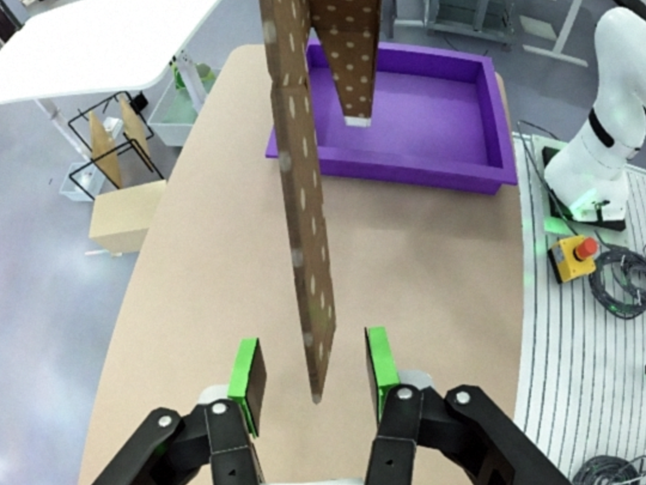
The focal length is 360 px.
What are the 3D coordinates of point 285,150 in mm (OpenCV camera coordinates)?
(-13, -31, 119)

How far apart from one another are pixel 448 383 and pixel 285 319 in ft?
0.78

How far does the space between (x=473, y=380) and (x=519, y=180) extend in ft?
1.55

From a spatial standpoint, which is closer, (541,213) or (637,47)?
(637,47)

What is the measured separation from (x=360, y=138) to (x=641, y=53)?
49.4cm

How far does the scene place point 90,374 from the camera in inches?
50.28

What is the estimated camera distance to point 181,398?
0.44 m

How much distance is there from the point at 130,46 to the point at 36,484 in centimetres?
188.7

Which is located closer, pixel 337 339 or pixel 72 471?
pixel 337 339

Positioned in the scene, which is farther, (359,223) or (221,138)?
(221,138)

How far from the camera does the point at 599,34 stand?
396 mm

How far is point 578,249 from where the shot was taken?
1.820 feet

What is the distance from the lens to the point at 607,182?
546 millimetres

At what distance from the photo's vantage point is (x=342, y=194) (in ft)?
1.82

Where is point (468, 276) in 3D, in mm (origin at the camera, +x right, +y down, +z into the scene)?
(209, 48, 492)

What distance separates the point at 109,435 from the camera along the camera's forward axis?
16.40 inches

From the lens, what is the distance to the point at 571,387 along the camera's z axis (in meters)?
0.53
